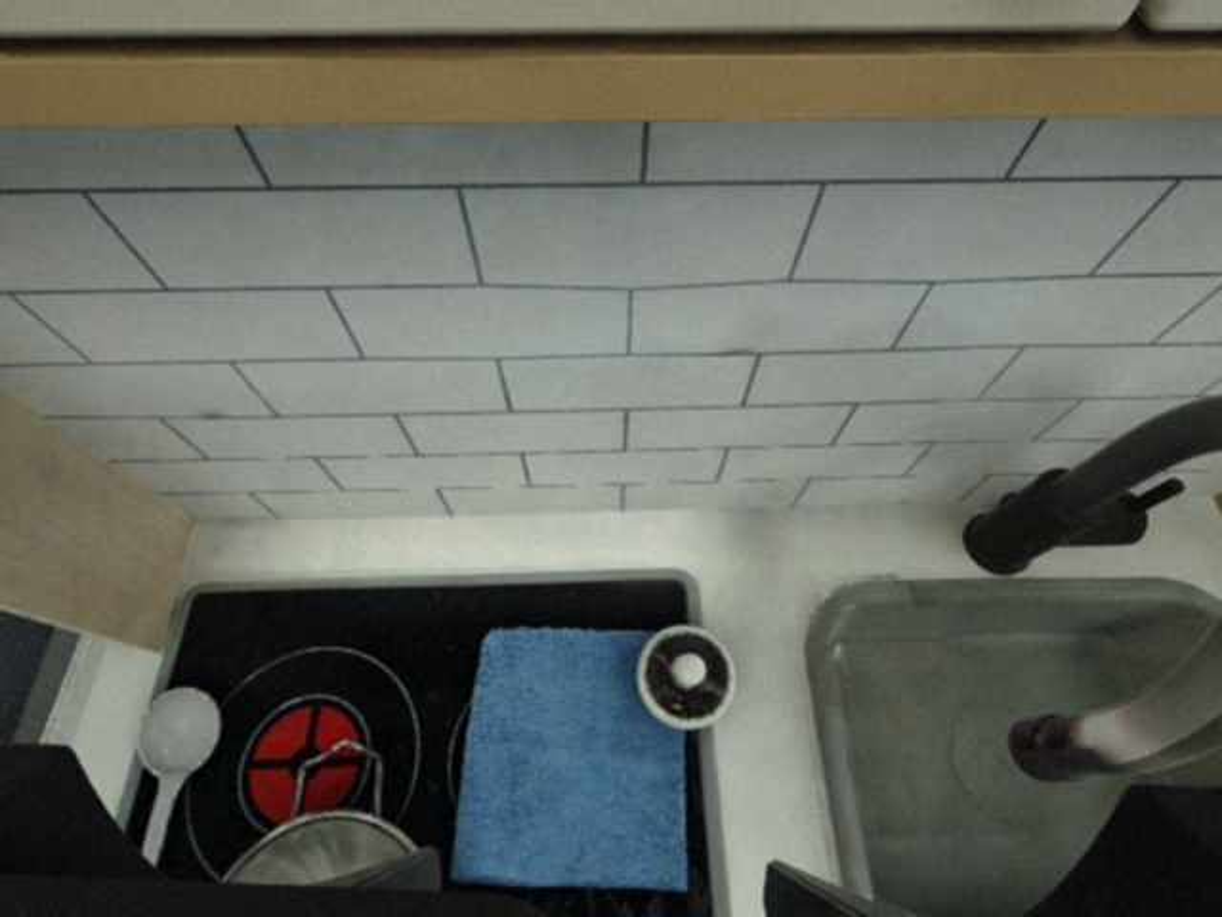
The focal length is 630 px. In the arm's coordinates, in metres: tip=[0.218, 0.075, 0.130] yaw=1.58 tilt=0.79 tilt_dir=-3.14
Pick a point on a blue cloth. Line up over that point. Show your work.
Blue cloth: at (543, 807)
Where the gripper would land: (602, 831)
Error right in the picture: about -0.028 m
Error up in the picture: about 0.009 m
Picture right, in the arm's axes = (cos(yaw), sin(yaw)) = (cos(1.58), sin(1.58)) = (-0.009, 1.000)
Picture up, in the arm's axes = (-sin(yaw), cos(yaw)) = (-1.000, -0.009)
Move = error right * picture right + error up * picture up = -0.028 * (-0.009, 1.000) + 0.009 * (-1.000, -0.009) = (-0.009, -0.028) m
Goal = tip + move = (0.218, 0.075) + (-0.009, -0.028) = (0.209, 0.047) m
Distance to move = sqrt((-0.009)^2 + (-0.028)^2) = 0.029 m
Already lined up (within 0.02 m)? 0.029 >= 0.02, so no
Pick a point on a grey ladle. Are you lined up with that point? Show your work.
Grey ladle: at (184, 730)
Where the gripper would land: (602, 831)
Error right in the picture: about -0.204 m
Error up in the picture: about 0.035 m
Picture right, in the arm's axes = (cos(yaw), sin(yaw)) = (cos(1.58), sin(1.58)) = (-0.009, 1.000)
Picture up, in the arm's axes = (-sin(yaw), cos(yaw)) = (-1.000, -0.009)
Move = error right * picture right + error up * picture up = -0.204 * (-0.009, 1.000) + 0.035 * (-1.000, -0.009) = (-0.033, -0.204) m
Goal = tip + move = (0.218, 0.075) + (-0.033, -0.204) = (0.185, -0.129) m
Distance to move = sqrt((-0.033)^2 + (-0.204)^2) = 0.207 m
Lined up (within 0.02 m)? 0.207 >= 0.02, so no
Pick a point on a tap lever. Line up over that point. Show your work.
Tap lever: at (1140, 520)
Where the gripper would land: (602, 831)
Error right in the picture: about 0.261 m
Error up in the picture: about 0.145 m
Picture right, in the arm's axes = (cos(yaw), sin(yaw)) = (cos(1.58), sin(1.58)) = (-0.009, 1.000)
Picture up, in the arm's axes = (-sin(yaw), cos(yaw)) = (-1.000, -0.009)
Move = error right * picture right + error up * picture up = 0.261 * (-0.009, 1.000) + 0.145 * (-1.000, -0.009) = (-0.147, 0.260) m
Goal = tip + move = (0.218, 0.075) + (-0.147, 0.260) = (0.071, 0.335) m
Distance to move = sqrt((-0.147)^2 + 0.260^2) = 0.299 m
Already lined up (within 0.02 m)? 0.299 >= 0.02, so no
